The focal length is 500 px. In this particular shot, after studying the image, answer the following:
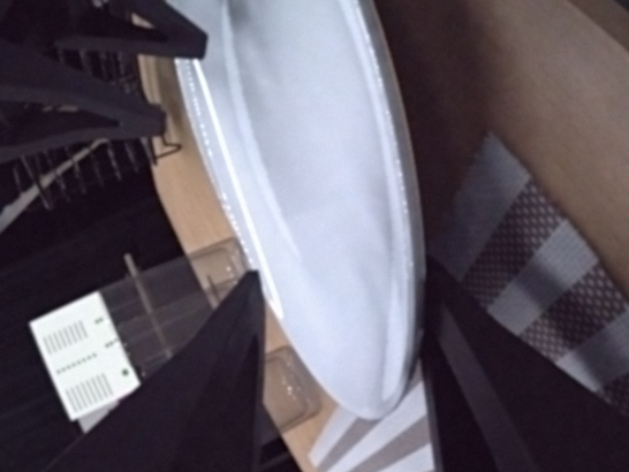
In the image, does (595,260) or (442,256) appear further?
(442,256)

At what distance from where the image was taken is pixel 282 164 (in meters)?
0.180

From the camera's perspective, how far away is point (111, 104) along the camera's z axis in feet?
0.473

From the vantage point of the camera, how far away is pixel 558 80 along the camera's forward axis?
8.2 cm

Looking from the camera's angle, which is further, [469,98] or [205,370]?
[469,98]

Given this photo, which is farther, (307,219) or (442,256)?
(307,219)

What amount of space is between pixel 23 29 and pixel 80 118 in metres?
0.056

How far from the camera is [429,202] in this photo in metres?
0.136

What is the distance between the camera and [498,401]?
5.9 centimetres

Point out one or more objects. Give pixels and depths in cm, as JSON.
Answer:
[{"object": "black wire cutlery basket", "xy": [150, 147], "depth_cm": 39.7}, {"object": "white plate", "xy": [265, 109], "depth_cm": 17.8}]

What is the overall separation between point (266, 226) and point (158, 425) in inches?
6.90

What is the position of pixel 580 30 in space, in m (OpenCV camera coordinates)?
(0.045, -0.037, 0.074)

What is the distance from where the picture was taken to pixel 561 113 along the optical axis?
0.085 metres

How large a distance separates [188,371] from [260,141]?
139 millimetres

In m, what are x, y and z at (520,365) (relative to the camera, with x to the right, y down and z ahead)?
(0.029, 0.018, 0.065)

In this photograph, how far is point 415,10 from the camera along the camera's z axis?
11.0 cm

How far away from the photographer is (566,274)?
0.095 meters

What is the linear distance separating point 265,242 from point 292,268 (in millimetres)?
27
